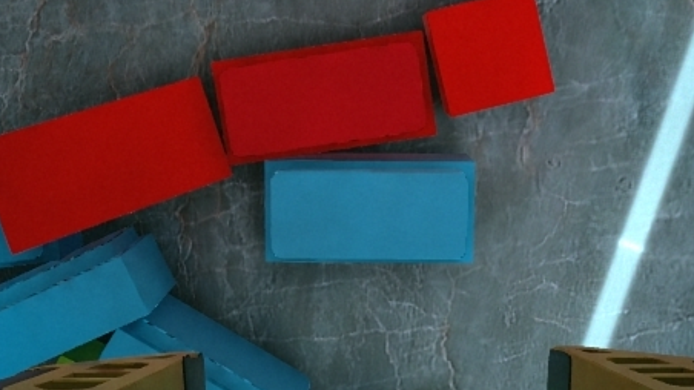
Give me the direct distance from the spot at pixel (178, 313) to the spot at pixel (191, 209). Give it in cm.
3.4 cm.
Estimate the distance from the camera to the small red toy brick at (475, 65). Give it in cm.
22.2 cm.
Compute the depth of the blue toy brick at (318, 209) in camera coordinates. Give it in cm.
23.1 cm.
Could you estimate how far the spot at pixel (148, 115) is from the camera? Give it in cm.
22.4 cm.
